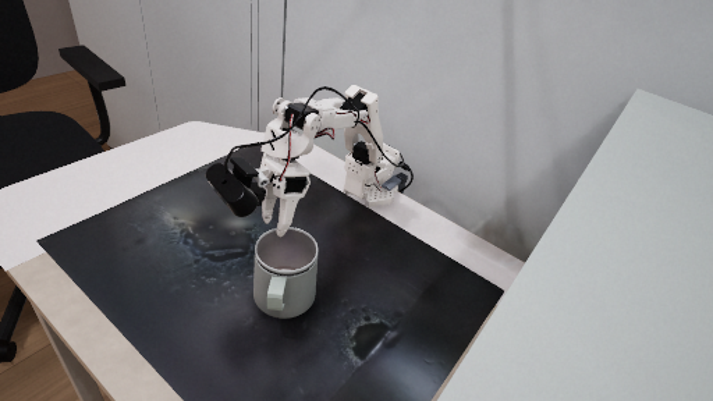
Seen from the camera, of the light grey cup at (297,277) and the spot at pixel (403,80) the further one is the spot at pixel (403,80).
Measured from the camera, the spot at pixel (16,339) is 1.318 m away.
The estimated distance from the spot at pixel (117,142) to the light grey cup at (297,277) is 1.694 m.
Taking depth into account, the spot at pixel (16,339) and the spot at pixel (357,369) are 1.263 m apart.
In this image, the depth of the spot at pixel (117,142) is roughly 1.935 m.
